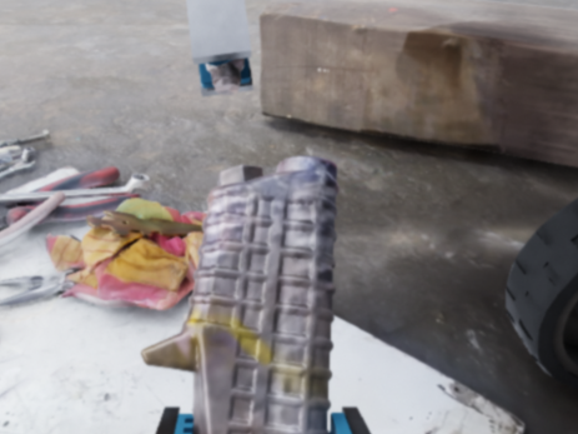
please estimate depth for the small silver needle nose pliers at (x=50, y=285)
A rough figure will do.
Answer: 16 inches from the camera.
please estimate depth for pixel (x=571, y=398)
A rough figure will do.
Answer: 15 inches from the camera.
please estimate depth for pixel (x=388, y=121)
A rough figure will do.
Answer: 26 inches from the camera.
please estimate depth for pixel (x=446, y=184)
A rough figure will do.
Answer: 25 inches from the camera.
please estimate depth for pixel (x=260, y=287)
A rough figure will do.
Answer: 5 inches from the camera.
please estimate depth for pixel (x=64, y=20)
A rough figure will do.
Answer: 45 inches from the camera.
Quick check: how far is the small silver needle nose pliers at (x=50, y=285) from pixel (x=388, y=121)? A rough figure will do.
Answer: About 18 inches, straight-line.
If I'm looking through this camera, how far away is pixel (x=5, y=51)? A rough figure will do.
Answer: 37 inches, roughly.
